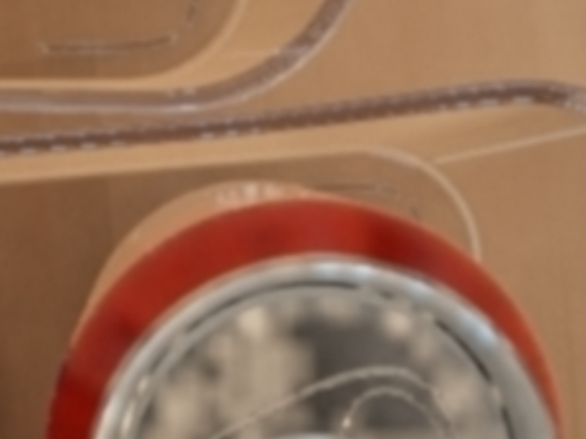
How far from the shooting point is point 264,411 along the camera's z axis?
0.155m

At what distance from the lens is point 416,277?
0.152 meters

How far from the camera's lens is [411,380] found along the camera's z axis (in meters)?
0.157

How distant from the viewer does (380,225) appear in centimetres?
16.5

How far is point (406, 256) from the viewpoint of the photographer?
0.529 feet

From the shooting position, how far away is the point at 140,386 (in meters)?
0.156

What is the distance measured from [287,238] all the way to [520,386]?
31 millimetres

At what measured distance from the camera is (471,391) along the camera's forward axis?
0.516 feet

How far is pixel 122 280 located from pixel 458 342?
0.041m

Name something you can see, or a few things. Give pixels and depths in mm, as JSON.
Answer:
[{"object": "red soda can", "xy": [231, 380], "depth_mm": 154}]

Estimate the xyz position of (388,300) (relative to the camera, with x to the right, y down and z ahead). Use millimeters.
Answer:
(11, 9, 158)

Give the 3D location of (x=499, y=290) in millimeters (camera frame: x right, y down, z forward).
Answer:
(25, 9, 169)

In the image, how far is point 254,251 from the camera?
15.9cm
